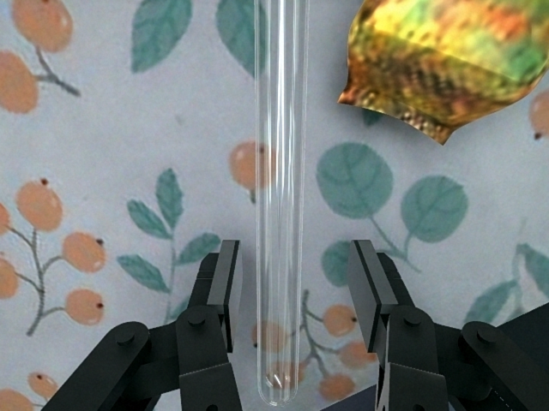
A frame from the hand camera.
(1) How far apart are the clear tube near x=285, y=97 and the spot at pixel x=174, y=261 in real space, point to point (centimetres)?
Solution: I'd say 9.3 centimetres.
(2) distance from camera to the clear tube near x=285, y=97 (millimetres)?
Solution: The camera is 128 millimetres from the clear tube near x=285, y=97.
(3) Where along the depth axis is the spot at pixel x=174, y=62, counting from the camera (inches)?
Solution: Estimated at 5.7 inches.
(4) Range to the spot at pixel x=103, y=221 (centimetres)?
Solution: Maybe 16.3 centimetres.
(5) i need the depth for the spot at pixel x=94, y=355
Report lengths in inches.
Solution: About 3.6 inches.
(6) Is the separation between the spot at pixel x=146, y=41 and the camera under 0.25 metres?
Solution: yes
